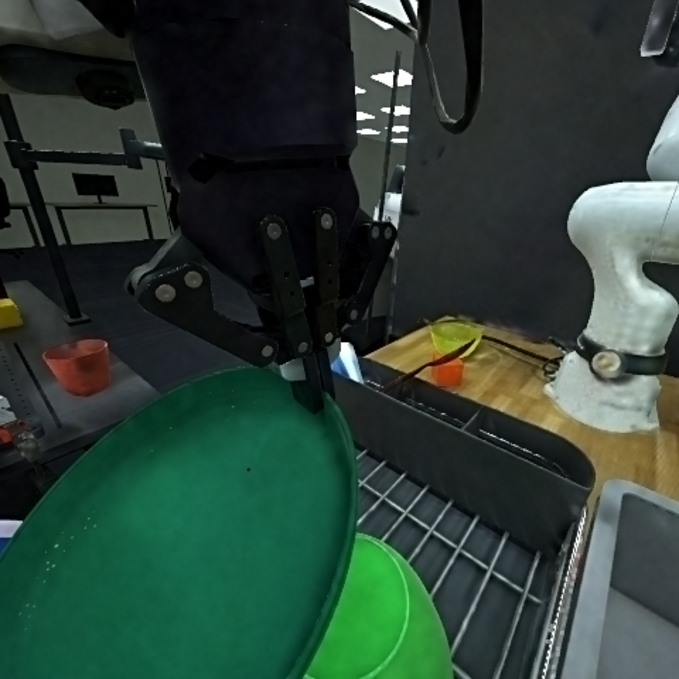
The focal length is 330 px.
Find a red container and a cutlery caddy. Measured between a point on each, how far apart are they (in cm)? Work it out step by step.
Red container: at (67, 362), depth ≈ 54.2 cm
Cutlery caddy: at (531, 487), depth ≈ 28.5 cm
Gap in the image plane ≈ 64.5 cm
Depth gap = 54.2 - 28.5 = 25.7 cm
Straight-line distance = sqrt(gap in the image plane^2 + depth gap^2) = sqrt(64.5^2 + 25.7^2) = 69.4 cm
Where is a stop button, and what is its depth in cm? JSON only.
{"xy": [3, 309], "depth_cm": 81.1}
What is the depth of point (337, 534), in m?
0.148
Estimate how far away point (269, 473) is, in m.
0.180
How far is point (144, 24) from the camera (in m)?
0.092
